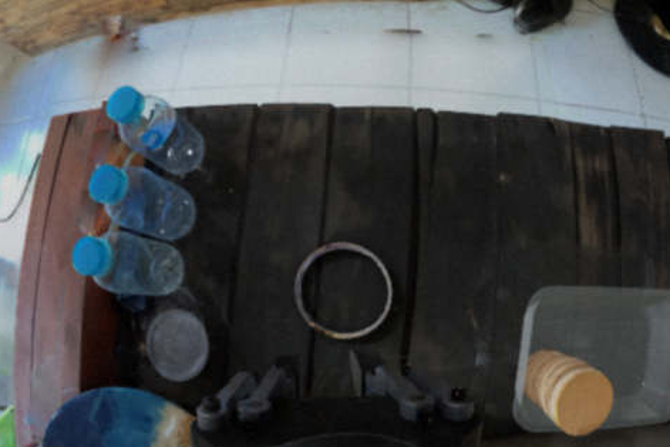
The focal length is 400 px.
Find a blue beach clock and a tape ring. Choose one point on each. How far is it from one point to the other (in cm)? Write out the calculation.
Blue beach clock: pixel (91, 443), depth ≈ 30.1 cm
Tape ring: pixel (354, 335), depth ≈ 32.4 cm
Difference across the image ≈ 27.9 cm
Depth difference = 32.4 − 30.1 = 2.3 cm
Distance = √(difference across the image² + depth difference²) = √(27.9² + 2.3²) = 28.0 cm
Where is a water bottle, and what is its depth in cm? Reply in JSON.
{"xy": [130, 188], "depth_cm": 29.8}
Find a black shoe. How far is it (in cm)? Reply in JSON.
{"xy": [554, 7], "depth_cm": 103.1}
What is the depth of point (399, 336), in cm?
33.4
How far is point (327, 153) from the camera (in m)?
0.38
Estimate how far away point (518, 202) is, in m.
0.33
